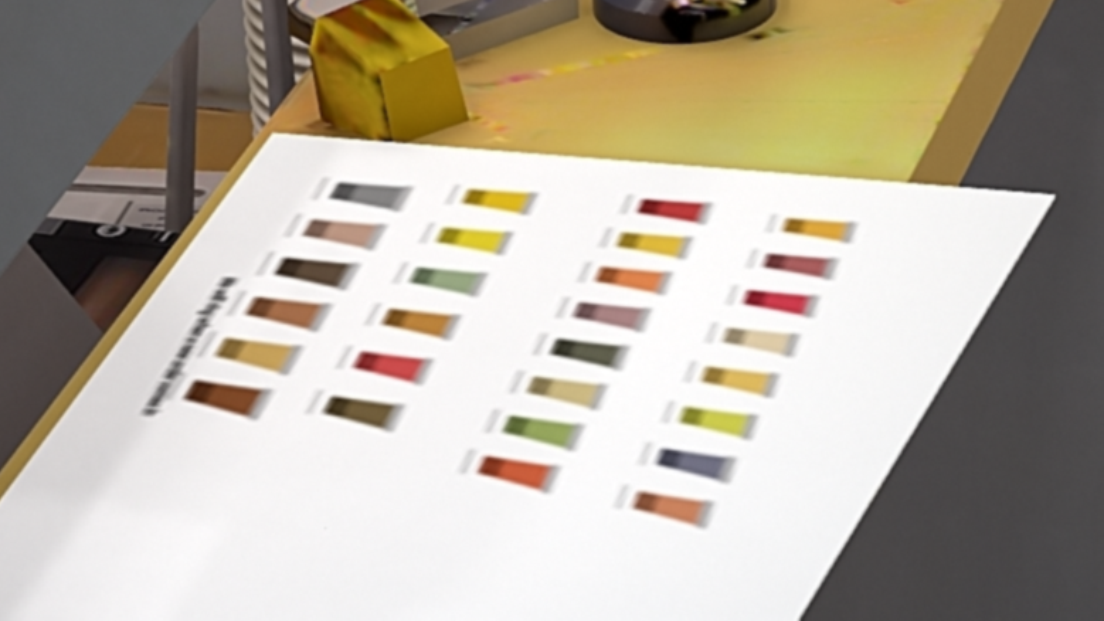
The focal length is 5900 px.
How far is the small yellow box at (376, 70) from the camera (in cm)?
221.8
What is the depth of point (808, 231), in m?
2.104
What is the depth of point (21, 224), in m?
1.921
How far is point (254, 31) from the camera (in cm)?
259.6
